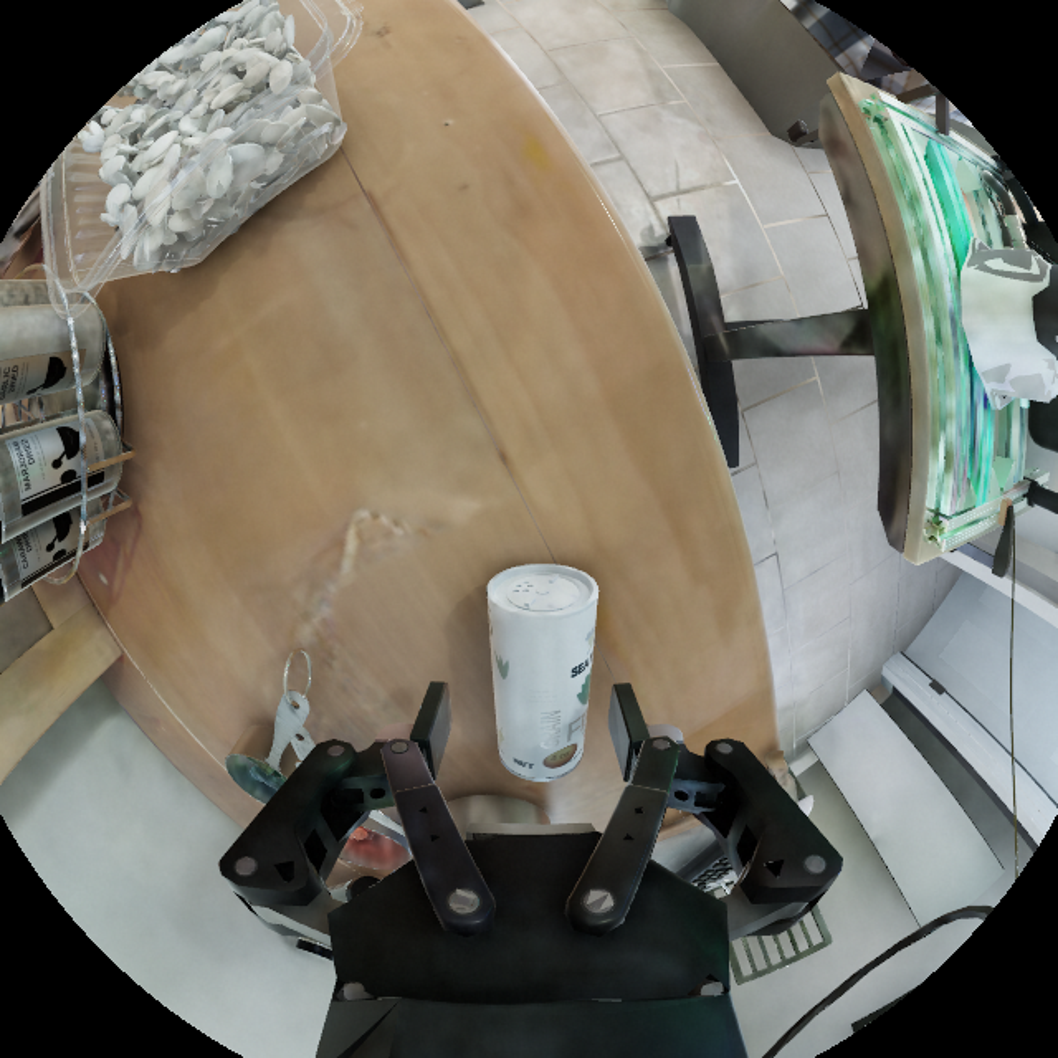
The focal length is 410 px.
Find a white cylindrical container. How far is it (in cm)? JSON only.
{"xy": [538, 619], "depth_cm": 13.2}
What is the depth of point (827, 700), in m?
1.424
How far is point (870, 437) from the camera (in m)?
1.036
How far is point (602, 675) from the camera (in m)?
0.192
